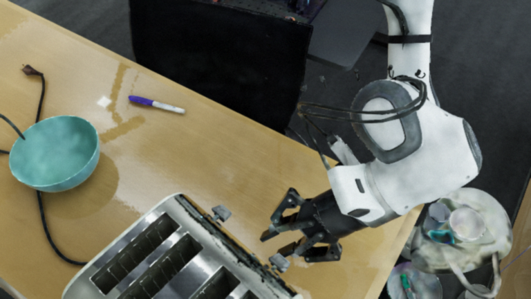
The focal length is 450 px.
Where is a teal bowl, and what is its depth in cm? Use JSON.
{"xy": [62, 160], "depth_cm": 93.4}
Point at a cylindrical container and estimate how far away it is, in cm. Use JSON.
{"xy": [437, 216], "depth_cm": 155.1}
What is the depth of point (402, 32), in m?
0.66
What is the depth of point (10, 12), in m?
1.23
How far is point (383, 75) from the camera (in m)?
2.14
